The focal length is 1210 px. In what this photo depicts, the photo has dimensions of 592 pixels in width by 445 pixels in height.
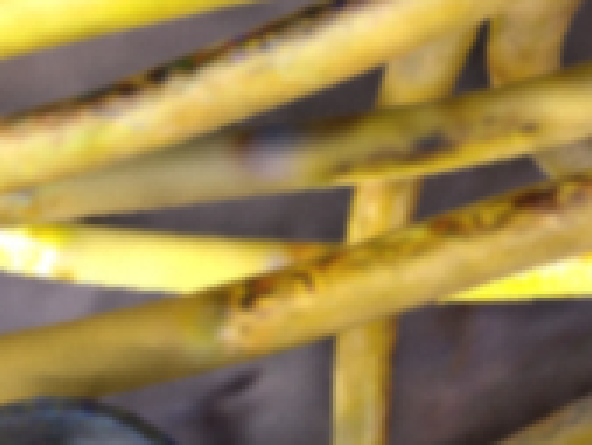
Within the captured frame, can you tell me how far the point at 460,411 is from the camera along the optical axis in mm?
150

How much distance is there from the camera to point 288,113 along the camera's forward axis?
11.7 centimetres

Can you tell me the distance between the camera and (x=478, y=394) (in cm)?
14.8

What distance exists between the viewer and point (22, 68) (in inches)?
4.28

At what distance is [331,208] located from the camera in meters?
0.126

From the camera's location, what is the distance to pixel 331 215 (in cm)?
12.6

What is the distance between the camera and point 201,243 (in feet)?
0.396

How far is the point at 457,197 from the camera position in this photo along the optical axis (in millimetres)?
127

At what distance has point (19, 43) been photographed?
0.078 metres
